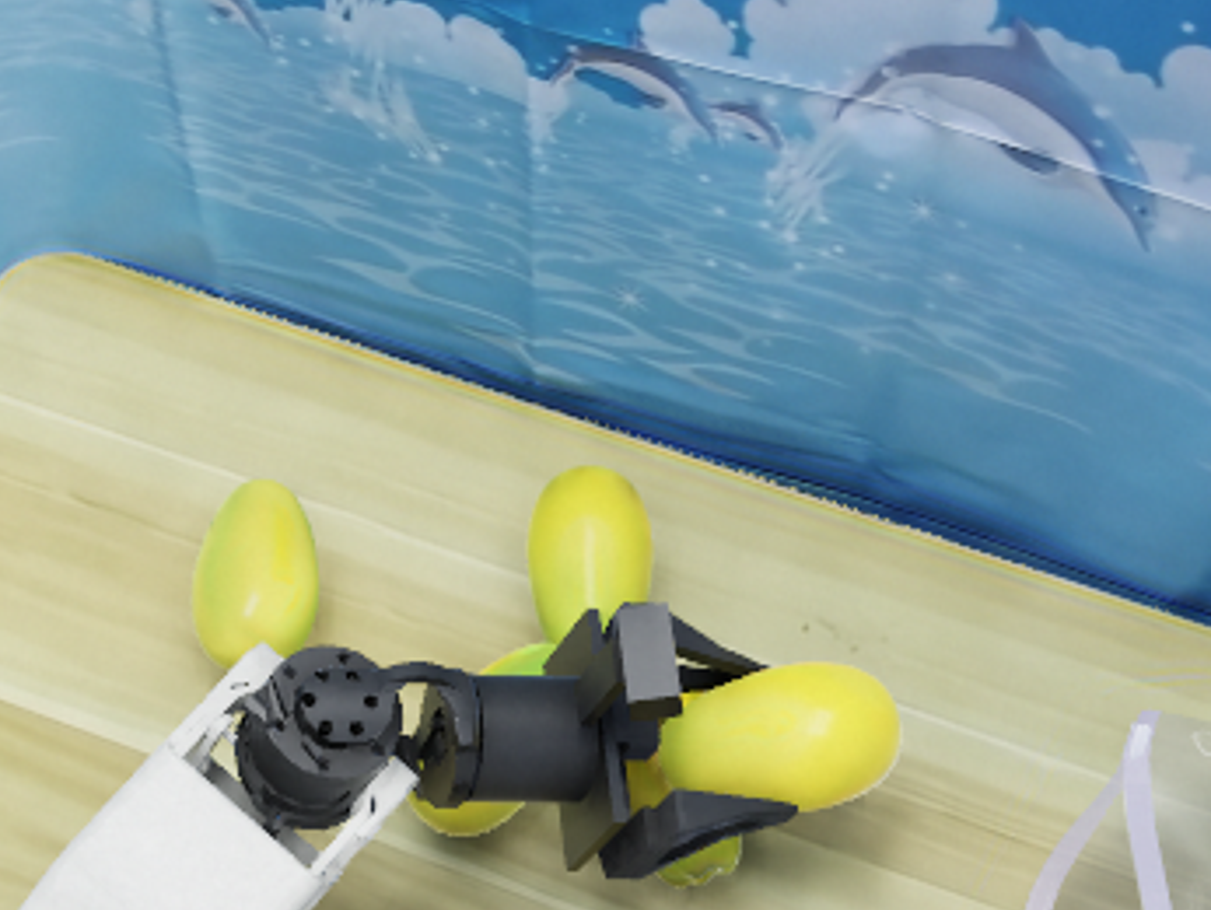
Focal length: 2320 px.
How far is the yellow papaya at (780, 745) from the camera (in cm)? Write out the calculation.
Physical size ~ 6.1 cm
Edges: (780, 665), (780, 800)
Apparent size = 800 - 665 = 135 px
Distance = focal length * physical size / apparent size = 2320 * 6.1 / 135 = 104.8 cm
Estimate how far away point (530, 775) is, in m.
1.015
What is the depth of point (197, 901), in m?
0.960
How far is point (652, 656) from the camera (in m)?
0.965
